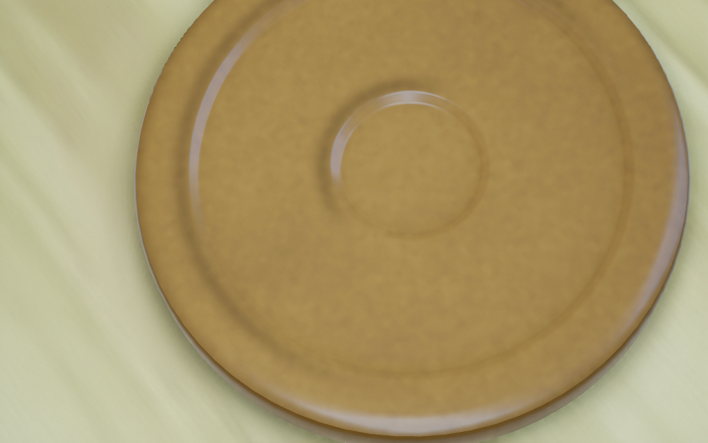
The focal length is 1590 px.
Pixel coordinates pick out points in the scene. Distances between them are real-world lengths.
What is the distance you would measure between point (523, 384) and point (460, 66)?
0.07m

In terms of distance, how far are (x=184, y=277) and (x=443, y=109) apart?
0.206 ft

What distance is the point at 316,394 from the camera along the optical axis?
0.30 metres

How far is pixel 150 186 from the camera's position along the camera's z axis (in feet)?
1.05

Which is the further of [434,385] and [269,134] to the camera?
[269,134]

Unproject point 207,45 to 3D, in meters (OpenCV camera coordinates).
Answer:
(-0.030, -0.036, 0.328)

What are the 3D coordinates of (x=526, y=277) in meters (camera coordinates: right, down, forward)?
(0.034, 0.011, 0.310)

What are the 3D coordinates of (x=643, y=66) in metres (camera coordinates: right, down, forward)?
(0.059, -0.031, 0.322)

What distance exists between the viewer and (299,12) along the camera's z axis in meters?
0.33

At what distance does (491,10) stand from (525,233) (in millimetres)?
49

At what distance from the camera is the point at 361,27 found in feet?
1.08

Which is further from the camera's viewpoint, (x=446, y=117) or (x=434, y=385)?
(x=446, y=117)

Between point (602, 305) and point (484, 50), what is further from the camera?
point (484, 50)

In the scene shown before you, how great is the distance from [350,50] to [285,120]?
0.067 feet

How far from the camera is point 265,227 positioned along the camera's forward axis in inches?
12.44

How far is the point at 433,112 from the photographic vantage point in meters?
0.32

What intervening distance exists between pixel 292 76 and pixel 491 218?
51 mm

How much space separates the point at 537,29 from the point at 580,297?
0.191ft

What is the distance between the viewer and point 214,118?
0.32m

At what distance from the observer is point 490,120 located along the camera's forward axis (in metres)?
0.32

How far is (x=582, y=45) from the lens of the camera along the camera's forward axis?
325 millimetres
